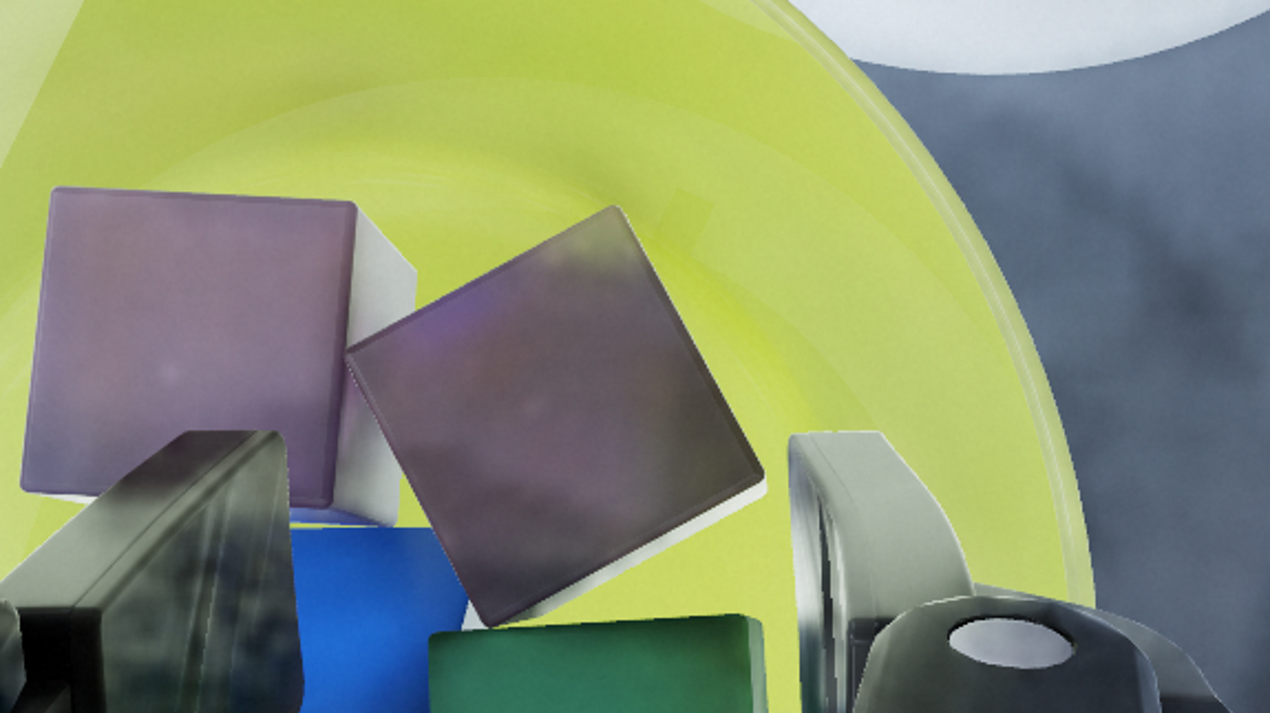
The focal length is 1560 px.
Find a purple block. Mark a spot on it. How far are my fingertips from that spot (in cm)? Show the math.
Where the fingertips would meet: at (551, 569), depth ≈ 11.4 cm
Purple block: at (557, 488), depth ≈ 12.2 cm
Forward = object depth − fingertip depth = 12.2 − 11.4 = 0.8 cm
Right of the fingertips ≈ 0.0 cm
Down from the fingertips ≈ -0.6 cm
Total distance = √(forward² + right² + down²) = √(0.8² + 0.0² + (-0.6)²) = 1.0 cm
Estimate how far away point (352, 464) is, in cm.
12.9
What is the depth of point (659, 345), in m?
0.123
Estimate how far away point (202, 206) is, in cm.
12.6
